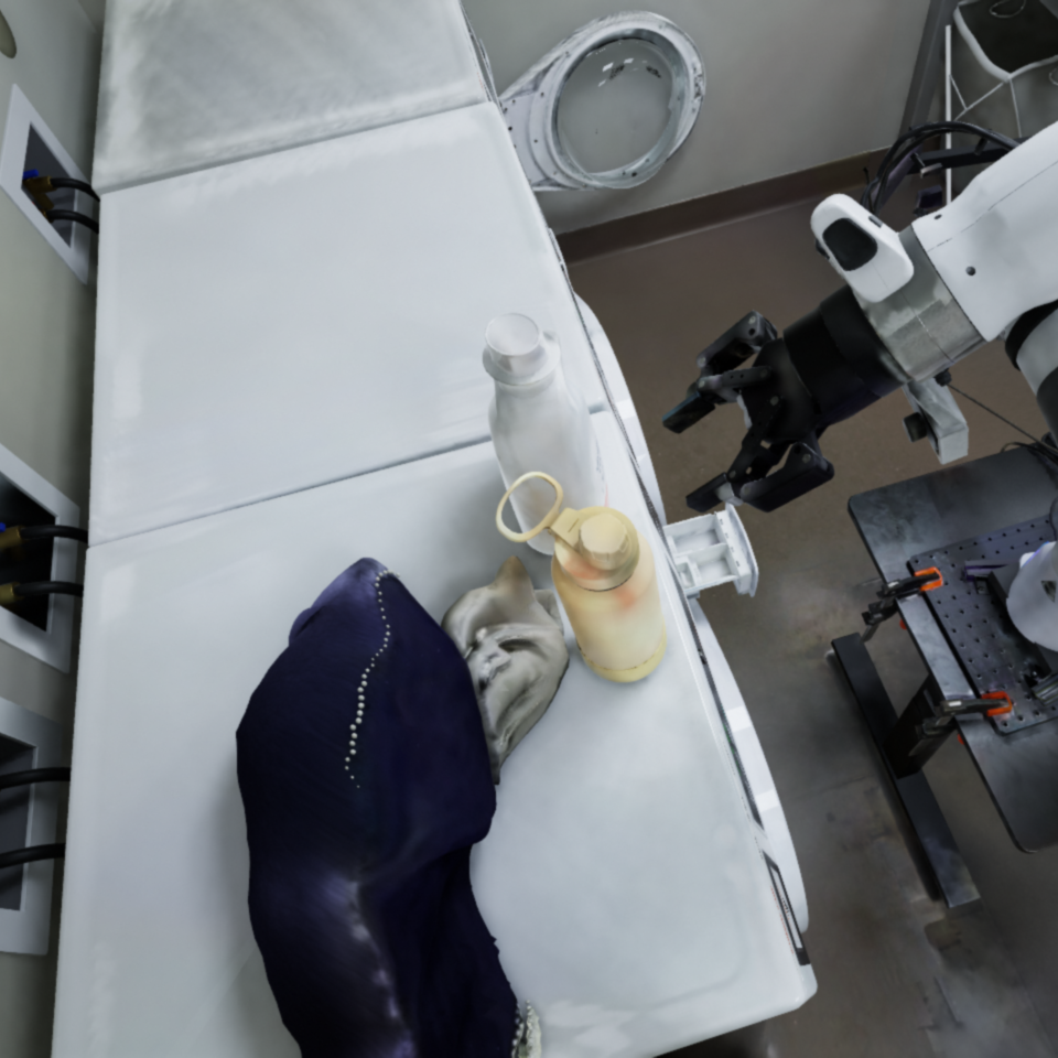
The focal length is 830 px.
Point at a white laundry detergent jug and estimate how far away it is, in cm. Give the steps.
Pixel: (557, 416)
Edge pixels: (489, 428), (586, 403)
Size in the image = sqrt((586 - 489)**2 + (428 - 403)**2) = 100 px
Physical size ~ 9.7 cm
Depth = focal length * physical size / size in the image = 830 * 9.7 / 100 = 80.5 cm
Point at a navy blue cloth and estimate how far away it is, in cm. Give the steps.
Pixel: (375, 758)
Edge pixels: (248, 845), (495, 799)
Size in the image = sqrt((495 - 248)**2 + (845 - 799)**2) = 251 px
Physical size ~ 21.4 cm
Depth = focal length * physical size / size in the image = 830 * 21.4 / 251 = 70.8 cm
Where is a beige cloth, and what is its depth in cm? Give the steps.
Pixel: (507, 671)
Edge pixels: (472, 681), (567, 649)
Size in the image = sqrt((567 - 472)**2 + (681 - 649)**2) = 100 px
Physical size ~ 10.4 cm
Depth = focal length * physical size / size in the image = 830 * 10.4 / 100 = 86.3 cm
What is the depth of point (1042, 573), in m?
1.152
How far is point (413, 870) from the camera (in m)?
0.684
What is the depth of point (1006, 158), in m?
0.470
